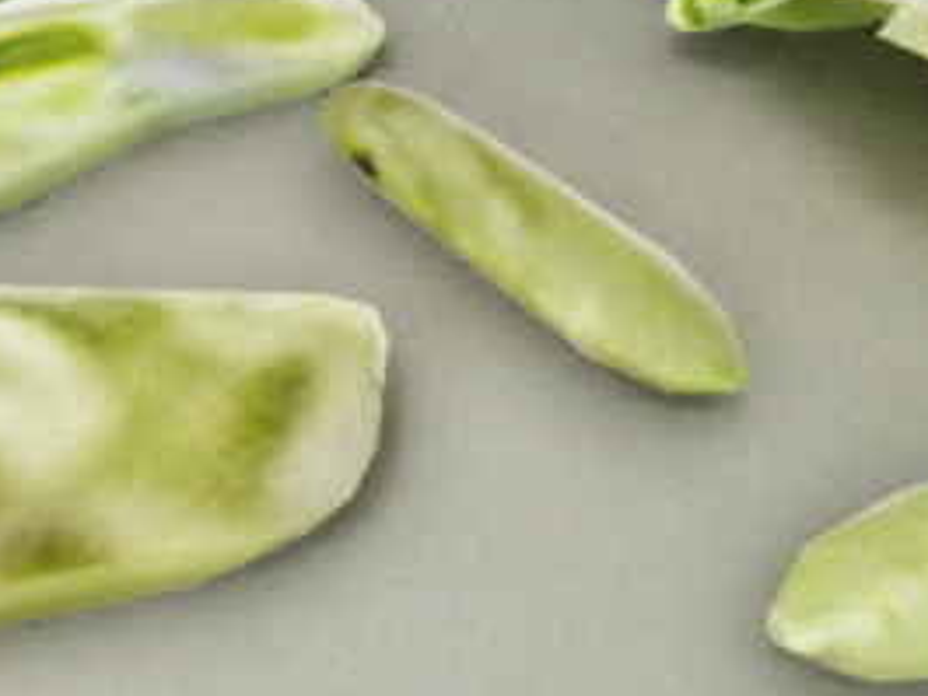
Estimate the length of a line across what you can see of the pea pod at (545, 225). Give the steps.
Real size ≈ 1.2 cm
Opposite edges: (503, 290), (570, 188)
Size in the image = √((570 - 503)² + (290 - 188)²) = 122 px
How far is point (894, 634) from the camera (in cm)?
6.6
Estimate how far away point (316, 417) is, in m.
0.082
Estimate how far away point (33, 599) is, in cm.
7.0
